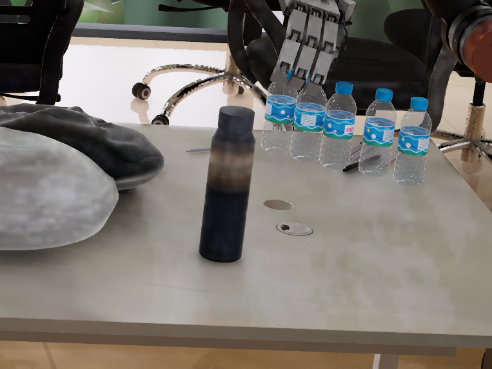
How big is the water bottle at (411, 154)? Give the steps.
True size ≈ 14.3 cm
Opposite edges: (407, 185), (418, 110)
Size in pixels = √((418 - 407)² + (185 - 110)²) = 76 px
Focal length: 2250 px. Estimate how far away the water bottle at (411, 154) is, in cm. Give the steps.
Depth = focal length · true size / size in pixels = 2250 · 14.3 / 76 = 423.4 cm
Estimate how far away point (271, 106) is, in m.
4.26
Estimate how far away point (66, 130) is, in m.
3.82
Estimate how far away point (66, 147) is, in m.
3.76
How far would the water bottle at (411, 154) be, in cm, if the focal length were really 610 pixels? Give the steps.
Depth = focal length · true size / size in pixels = 610 · 14.3 / 76 = 114.8 cm
